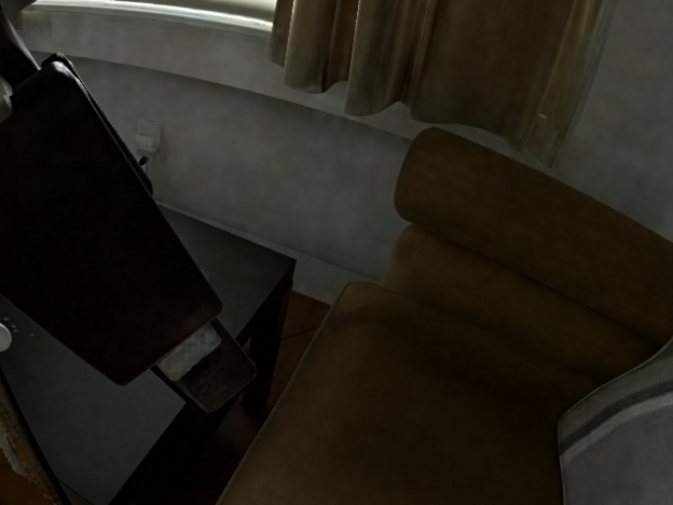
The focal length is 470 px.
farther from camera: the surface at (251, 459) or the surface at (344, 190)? The surface at (344, 190).
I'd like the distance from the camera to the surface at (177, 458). 723 mm.
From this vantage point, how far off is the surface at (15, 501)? 726 mm.
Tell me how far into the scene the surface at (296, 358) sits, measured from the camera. 1261 mm.
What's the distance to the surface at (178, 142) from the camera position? 1312 mm.
